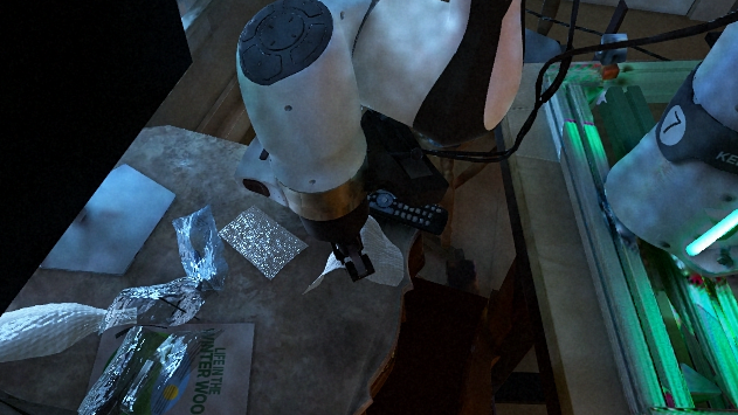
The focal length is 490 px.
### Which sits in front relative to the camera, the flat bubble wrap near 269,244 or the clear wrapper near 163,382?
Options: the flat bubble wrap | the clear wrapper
the clear wrapper

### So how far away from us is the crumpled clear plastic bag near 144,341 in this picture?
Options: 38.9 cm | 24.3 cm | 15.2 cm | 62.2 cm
62.2 cm

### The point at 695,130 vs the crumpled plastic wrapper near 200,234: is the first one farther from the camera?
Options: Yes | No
No

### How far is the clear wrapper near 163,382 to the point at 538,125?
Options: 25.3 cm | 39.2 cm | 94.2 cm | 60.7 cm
60.7 cm

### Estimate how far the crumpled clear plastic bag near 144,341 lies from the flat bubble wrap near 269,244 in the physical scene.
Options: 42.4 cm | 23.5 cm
23.5 cm

